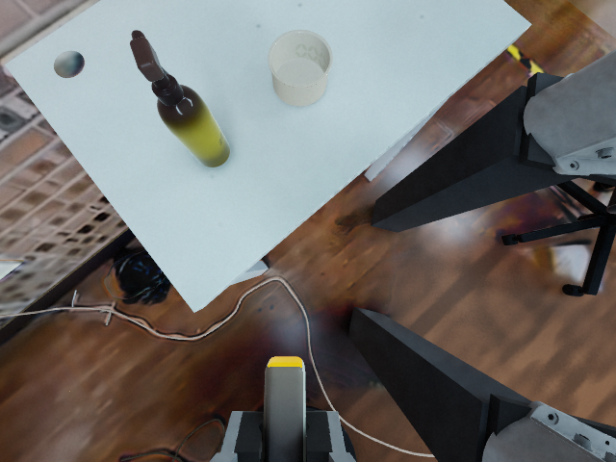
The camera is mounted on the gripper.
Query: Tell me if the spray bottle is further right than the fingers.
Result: no
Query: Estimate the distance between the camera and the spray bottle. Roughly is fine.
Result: 0.27 m
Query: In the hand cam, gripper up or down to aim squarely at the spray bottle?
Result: up
